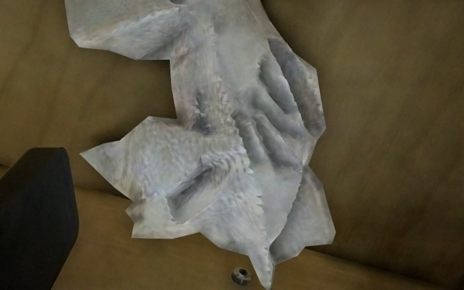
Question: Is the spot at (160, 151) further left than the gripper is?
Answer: Yes.

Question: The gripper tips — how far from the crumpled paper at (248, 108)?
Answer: 1.9 cm.

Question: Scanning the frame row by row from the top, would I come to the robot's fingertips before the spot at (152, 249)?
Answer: Yes.

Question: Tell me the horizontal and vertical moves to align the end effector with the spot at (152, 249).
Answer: 3.7 cm left, 4.9 cm down.

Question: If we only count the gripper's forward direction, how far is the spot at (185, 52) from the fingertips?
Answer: 3.0 cm.

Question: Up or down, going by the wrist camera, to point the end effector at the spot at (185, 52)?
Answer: Up.

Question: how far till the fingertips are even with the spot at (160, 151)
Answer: 1.9 cm.

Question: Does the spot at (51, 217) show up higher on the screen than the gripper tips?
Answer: No.

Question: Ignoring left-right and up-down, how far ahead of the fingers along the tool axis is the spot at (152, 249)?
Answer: 3.4 cm.

